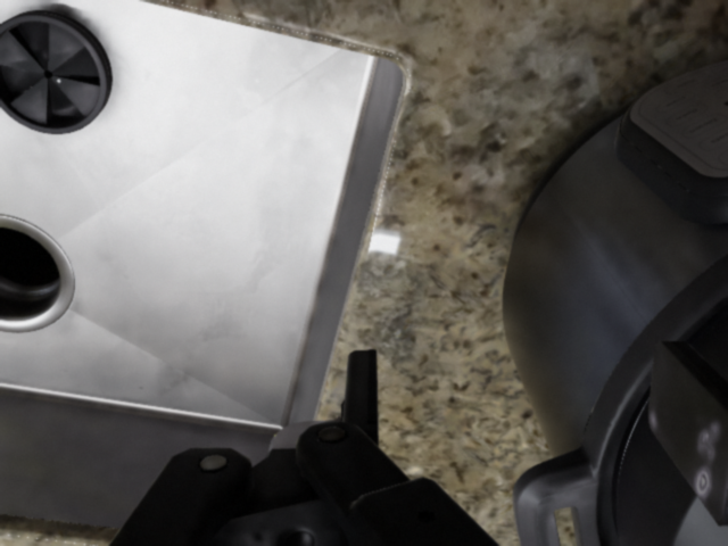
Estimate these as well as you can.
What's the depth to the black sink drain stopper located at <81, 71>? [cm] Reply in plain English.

Roughly 52.9 cm from the viewpoint.

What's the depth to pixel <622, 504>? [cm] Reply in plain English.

Roughly 27.6 cm from the viewpoint.

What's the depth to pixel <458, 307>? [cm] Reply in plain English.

Roughly 46.4 cm from the viewpoint.

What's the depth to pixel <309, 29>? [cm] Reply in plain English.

Roughly 37.8 cm from the viewpoint.

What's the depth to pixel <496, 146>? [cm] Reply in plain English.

Roughly 41.4 cm from the viewpoint.

